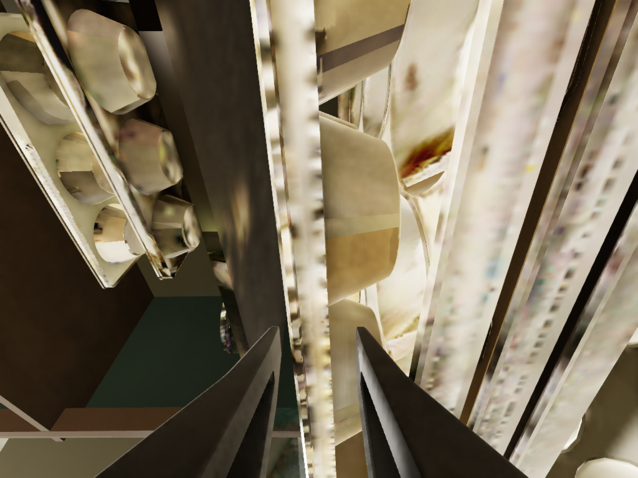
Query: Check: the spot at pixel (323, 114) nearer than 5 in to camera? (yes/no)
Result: no
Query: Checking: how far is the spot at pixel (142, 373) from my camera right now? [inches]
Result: 32.7 in
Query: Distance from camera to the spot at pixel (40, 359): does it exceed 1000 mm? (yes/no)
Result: no
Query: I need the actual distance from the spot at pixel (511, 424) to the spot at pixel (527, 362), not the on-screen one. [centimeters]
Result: 2.6 cm
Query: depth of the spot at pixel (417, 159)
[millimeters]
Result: 118 mm
